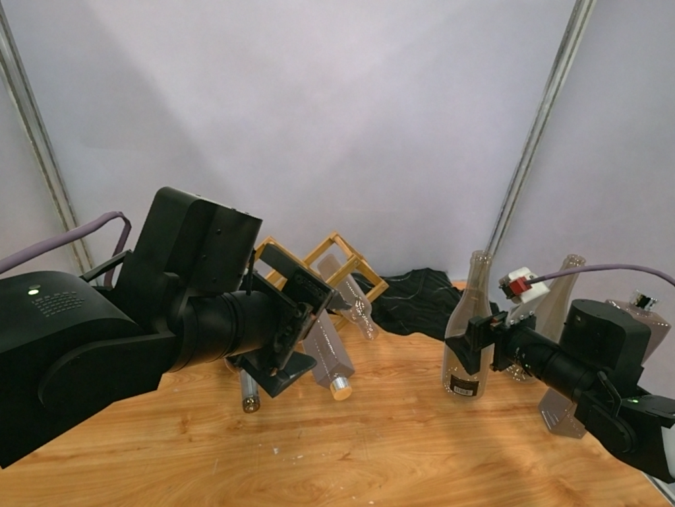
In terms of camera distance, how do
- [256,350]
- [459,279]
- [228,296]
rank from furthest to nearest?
1. [459,279]
2. [256,350]
3. [228,296]

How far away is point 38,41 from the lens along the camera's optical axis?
1.919 ft

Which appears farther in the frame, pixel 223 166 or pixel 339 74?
pixel 223 166

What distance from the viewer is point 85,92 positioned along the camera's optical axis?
63.4 centimetres

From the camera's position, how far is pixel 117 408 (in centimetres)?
53.5

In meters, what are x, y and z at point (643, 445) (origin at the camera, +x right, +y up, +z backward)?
(0.292, -0.183, -0.284)

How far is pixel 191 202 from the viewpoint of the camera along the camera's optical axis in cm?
17.9

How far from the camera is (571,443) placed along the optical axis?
546 millimetres

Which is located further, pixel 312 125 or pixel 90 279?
pixel 312 125

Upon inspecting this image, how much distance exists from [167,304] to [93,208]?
2.565 feet

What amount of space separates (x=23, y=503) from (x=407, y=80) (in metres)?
1.013

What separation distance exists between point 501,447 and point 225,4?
3.260ft

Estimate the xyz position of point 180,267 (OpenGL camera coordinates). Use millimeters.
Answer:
(-98, -9, -187)

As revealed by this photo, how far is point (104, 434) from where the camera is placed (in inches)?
19.47

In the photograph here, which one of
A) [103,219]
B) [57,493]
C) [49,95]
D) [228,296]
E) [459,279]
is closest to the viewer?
[103,219]

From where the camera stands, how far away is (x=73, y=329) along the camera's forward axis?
0.134m

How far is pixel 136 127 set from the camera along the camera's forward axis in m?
0.679

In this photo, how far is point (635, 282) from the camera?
1.924ft

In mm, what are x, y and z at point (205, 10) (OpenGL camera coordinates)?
(-266, 488, -599)

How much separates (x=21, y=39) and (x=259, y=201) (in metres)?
0.538

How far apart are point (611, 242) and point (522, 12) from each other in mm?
553

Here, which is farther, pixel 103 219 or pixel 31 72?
pixel 31 72

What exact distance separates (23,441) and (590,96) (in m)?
1.003
